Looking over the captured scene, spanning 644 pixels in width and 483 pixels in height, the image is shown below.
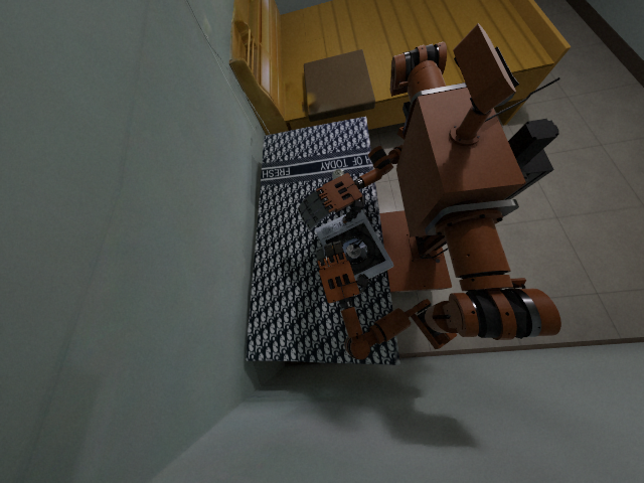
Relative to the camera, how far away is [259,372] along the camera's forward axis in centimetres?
111.3

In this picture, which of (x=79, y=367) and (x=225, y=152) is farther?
(x=225, y=152)

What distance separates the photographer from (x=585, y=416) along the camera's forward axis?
0.59 m

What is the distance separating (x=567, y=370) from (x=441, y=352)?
0.59 m

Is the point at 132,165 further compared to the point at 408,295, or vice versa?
the point at 408,295

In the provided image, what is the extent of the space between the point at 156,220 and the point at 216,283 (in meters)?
0.35

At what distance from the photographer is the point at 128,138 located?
574mm

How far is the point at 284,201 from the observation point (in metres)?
1.18

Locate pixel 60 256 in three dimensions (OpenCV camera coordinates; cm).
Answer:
(-53.3, 3.0, 40.7)

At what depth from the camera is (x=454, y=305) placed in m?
0.45

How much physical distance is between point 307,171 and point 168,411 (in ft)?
3.88

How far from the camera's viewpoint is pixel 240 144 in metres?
1.28

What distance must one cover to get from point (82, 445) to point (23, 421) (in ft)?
0.41

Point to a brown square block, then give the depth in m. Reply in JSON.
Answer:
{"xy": [327, 99], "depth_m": 1.576}

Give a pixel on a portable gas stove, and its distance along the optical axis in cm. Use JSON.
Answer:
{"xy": [323, 231], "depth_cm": 99.7}

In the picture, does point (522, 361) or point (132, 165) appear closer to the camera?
point (132, 165)

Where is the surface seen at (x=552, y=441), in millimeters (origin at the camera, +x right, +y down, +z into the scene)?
(590, 510, 509)

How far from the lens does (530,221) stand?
163.1 centimetres

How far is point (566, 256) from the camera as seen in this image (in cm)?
151.7
